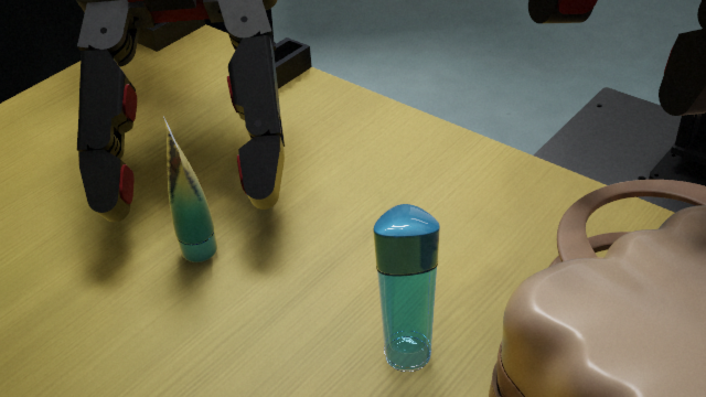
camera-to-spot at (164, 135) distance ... 87.5 centimetres
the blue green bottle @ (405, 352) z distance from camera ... 61.3 centimetres
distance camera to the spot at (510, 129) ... 209.8 centimetres
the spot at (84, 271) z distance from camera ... 72.7 centimetres
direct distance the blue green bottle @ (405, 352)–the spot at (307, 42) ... 195.2 centimetres
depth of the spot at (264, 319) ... 67.5 centimetres
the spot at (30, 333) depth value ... 67.6 centimetres
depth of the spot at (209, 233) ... 71.4 centimetres
